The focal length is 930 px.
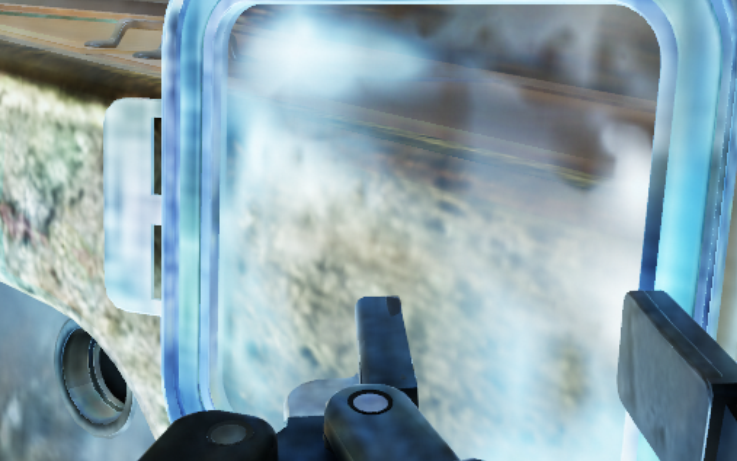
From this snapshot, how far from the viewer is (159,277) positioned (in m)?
0.32

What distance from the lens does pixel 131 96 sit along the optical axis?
12.53 inches

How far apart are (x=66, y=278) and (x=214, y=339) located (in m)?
0.08

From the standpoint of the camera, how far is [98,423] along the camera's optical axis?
769 millimetres

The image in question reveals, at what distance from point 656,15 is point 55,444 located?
730 mm

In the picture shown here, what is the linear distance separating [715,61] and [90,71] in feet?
0.73

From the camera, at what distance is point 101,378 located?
80.8 centimetres

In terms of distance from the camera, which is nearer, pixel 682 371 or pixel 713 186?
pixel 682 371

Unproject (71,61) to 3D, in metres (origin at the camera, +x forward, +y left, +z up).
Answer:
(0.342, 0.109, 0.062)

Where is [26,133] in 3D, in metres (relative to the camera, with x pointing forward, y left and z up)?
(0.355, 0.130, 0.037)

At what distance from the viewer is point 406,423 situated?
0.377 ft

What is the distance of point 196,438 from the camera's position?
0.367 feet

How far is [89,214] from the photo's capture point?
33.8cm

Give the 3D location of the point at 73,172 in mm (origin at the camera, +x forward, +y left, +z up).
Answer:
(341, 108, 21)

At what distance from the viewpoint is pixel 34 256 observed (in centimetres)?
36.2

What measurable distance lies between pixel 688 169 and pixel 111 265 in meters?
0.20

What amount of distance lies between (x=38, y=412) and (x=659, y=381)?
763 mm

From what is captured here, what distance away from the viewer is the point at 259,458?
0.11 meters

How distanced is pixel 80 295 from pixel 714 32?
0.803 feet
